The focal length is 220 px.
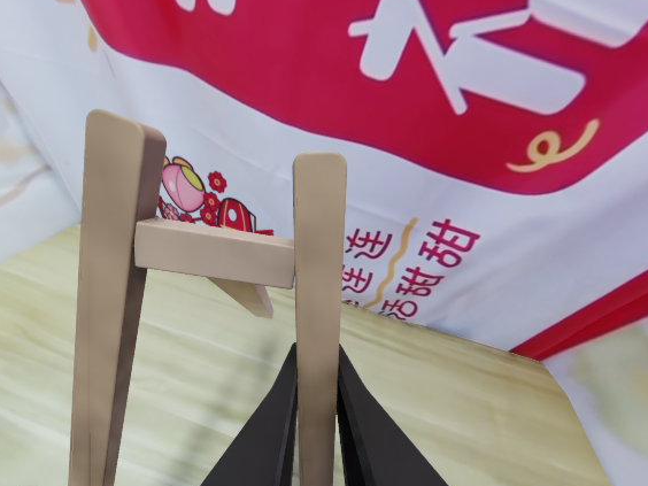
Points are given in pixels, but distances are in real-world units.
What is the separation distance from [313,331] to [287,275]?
1.05 inches

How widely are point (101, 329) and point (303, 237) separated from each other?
9.1cm

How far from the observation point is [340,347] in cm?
10.8

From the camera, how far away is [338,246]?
0.259 ft

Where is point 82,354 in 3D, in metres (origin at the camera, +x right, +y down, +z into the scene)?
(-0.102, 0.047, 0.083)

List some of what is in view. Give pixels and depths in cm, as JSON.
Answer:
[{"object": "light wooden easel stand", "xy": [123, 213], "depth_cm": 7.0}]

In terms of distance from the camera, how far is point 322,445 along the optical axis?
0.11 meters

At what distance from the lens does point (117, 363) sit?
0.282 feet

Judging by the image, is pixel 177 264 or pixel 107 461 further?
pixel 107 461

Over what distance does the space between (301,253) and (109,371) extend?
0.10 meters

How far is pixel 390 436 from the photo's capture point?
0.203 ft

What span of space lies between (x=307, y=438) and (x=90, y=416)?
10.3 cm

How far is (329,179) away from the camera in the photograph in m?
0.07

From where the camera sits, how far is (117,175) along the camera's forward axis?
0.07 metres

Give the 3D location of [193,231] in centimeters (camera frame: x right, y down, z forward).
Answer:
(-4.8, -0.4, 7.5)

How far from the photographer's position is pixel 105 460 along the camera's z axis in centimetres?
10.0

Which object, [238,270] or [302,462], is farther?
[302,462]

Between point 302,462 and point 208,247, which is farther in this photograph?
point 302,462
